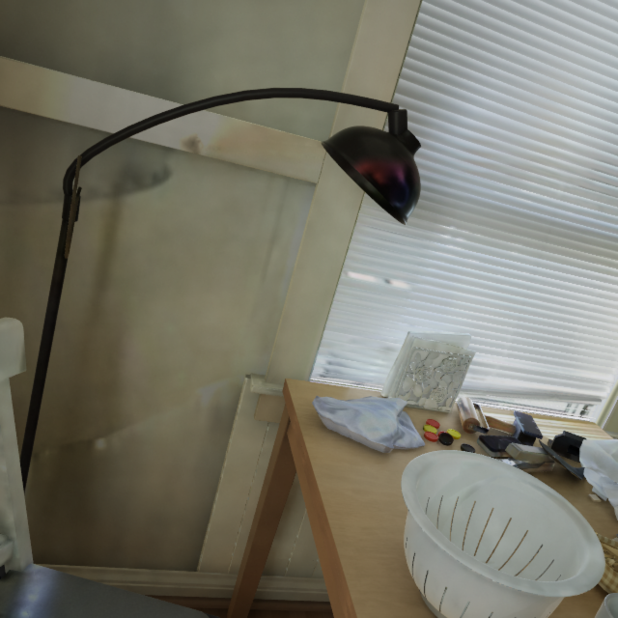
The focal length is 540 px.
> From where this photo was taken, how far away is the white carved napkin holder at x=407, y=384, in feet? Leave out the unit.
4.2
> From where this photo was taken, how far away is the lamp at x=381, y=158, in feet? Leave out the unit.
2.8
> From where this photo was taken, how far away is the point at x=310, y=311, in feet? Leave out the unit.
4.2
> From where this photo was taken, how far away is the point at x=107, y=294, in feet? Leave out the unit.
3.9
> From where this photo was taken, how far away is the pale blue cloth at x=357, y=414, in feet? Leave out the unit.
3.7
